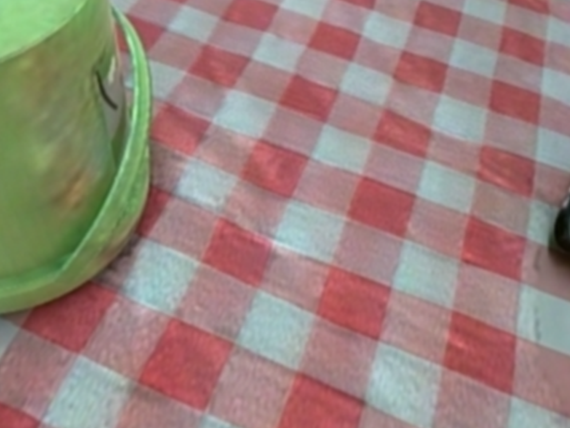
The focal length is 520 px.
> What's the distance from my viewpoint to the surface at (x=104, y=37)?
Somewhere near 17.2 centimetres.
> What's the distance from my viewpoint to the surface at (x=27, y=334)?
Somewhere near 20.6 centimetres.
> What's the distance from my viewpoint to the surface at (x=524, y=194)?
Somewhere near 31.1 centimetres.
> What's the distance from my viewpoint to the surface at (x=431, y=227)?
Somewhere near 28.5 centimetres.
> What's the distance from my viewpoint to the surface at (x=558, y=213)?
Somewhere near 30.1 centimetres.
> What's the distance from my viewpoint to the surface at (x=178, y=98)?
Somewhere near 30.0 centimetres.
> How far is the surface at (x=27, y=334) to the surface at (x=104, y=37)?
~12.8 centimetres
> Could you estimate how far the surface at (x=328, y=348) is from the camera?
Estimated at 23.4 centimetres.
